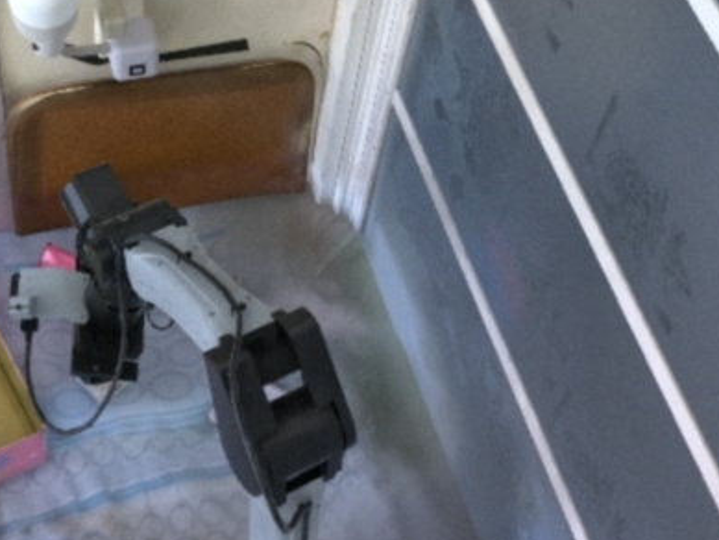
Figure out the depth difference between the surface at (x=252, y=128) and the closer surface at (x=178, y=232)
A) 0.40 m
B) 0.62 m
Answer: A
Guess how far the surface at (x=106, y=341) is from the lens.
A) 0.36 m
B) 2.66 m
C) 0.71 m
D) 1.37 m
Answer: D
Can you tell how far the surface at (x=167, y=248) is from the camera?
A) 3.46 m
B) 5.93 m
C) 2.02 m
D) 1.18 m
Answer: D
